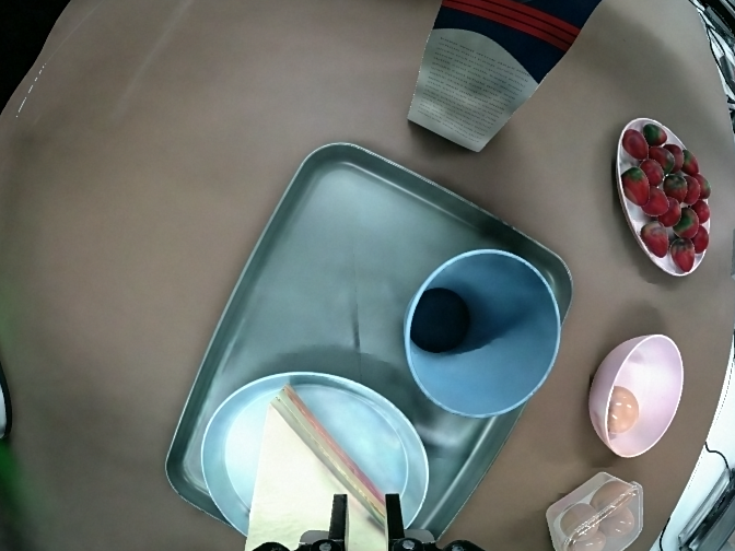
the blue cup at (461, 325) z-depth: 0.254 metres
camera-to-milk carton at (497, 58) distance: 0.157 metres
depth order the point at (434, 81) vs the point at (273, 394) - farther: the point at (273, 394)
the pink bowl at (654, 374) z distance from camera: 0.250 metres
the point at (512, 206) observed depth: 0.270 metres
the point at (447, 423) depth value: 0.254 metres
